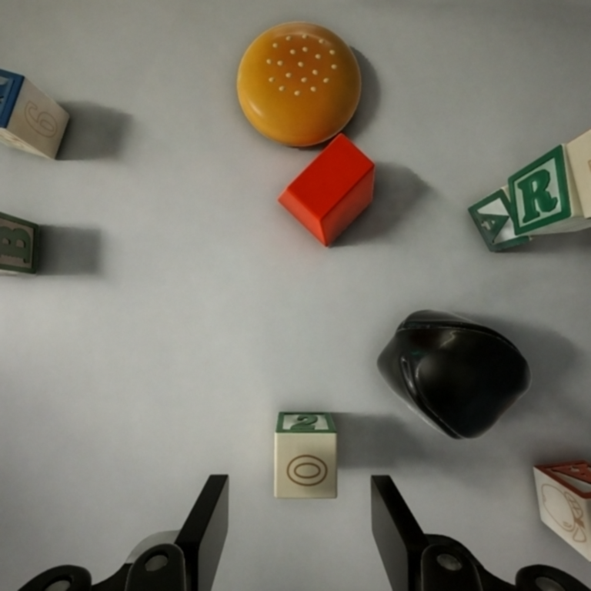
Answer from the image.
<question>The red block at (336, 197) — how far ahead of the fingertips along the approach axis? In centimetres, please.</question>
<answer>1.9 centimetres</answer>
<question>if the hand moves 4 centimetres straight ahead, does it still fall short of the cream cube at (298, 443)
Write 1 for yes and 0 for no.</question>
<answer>0</answer>
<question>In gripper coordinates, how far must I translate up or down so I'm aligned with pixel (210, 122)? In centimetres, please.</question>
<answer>18.7 centimetres up</answer>
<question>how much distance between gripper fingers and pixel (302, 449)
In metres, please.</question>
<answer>0.024 metres</answer>
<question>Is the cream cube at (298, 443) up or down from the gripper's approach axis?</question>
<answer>up</answer>
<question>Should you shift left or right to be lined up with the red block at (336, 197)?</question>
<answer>right</answer>
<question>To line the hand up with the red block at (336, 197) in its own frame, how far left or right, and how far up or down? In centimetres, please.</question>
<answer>1.8 centimetres right; 12.8 centimetres up</answer>
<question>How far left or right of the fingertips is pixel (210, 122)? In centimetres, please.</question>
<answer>5.3 centimetres left</answer>
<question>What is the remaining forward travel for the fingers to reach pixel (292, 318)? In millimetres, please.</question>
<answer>52 millimetres</answer>
